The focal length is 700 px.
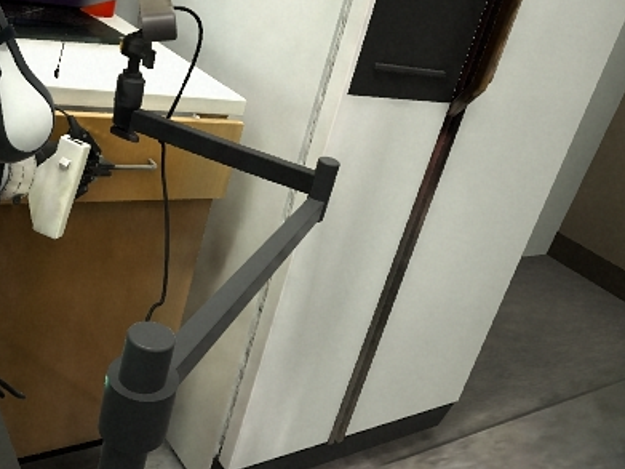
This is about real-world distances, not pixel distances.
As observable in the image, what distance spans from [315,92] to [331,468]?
1.004m

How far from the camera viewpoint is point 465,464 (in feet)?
6.412

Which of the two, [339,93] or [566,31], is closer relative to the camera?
[339,93]

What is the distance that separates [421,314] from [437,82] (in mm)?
575

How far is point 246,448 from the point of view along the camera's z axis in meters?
1.461

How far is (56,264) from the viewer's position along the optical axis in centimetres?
117.8

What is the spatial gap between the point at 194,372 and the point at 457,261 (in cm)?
63.8

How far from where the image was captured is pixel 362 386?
5.277ft

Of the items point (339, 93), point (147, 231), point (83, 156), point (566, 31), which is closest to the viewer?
point (83, 156)

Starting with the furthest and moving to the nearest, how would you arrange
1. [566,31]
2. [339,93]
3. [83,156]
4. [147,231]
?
[566,31] > [147,231] > [339,93] > [83,156]

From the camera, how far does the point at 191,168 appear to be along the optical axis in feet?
3.957

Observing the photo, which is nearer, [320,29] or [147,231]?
[320,29]

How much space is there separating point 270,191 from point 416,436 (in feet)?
3.307

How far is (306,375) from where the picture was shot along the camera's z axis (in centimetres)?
146.6

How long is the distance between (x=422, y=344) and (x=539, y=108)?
23.48 inches

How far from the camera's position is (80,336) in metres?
1.290

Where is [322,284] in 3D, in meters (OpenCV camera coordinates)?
(0.016, 0.094, 1.354)

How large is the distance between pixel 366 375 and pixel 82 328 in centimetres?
64.7

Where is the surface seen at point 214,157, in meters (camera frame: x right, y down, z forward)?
(-0.109, -0.086, 0.774)

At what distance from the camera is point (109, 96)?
1061mm

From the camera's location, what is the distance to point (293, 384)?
4.771 feet

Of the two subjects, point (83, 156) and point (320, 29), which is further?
point (320, 29)

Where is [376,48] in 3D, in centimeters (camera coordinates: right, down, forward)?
(10.3, -30.2, 114.5)
